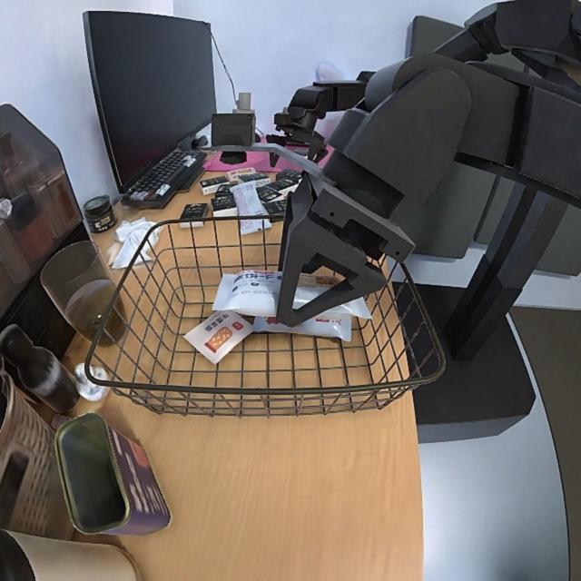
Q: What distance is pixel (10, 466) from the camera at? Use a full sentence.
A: Pixel (10, 466) lies at roughly 11.4 centimeters from the camera.
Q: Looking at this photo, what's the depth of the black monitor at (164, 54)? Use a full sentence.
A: The black monitor at (164, 54) lies at roughly 44.6 centimeters from the camera.
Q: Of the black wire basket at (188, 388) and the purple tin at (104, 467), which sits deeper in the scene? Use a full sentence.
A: Looking at the black wire basket at (188, 388) and the purple tin at (104, 467), the one further back is the purple tin.
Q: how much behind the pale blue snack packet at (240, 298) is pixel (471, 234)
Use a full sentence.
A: The extra depth of pixel (471, 234) over the pale blue snack packet at (240, 298) is 87.8 centimeters.
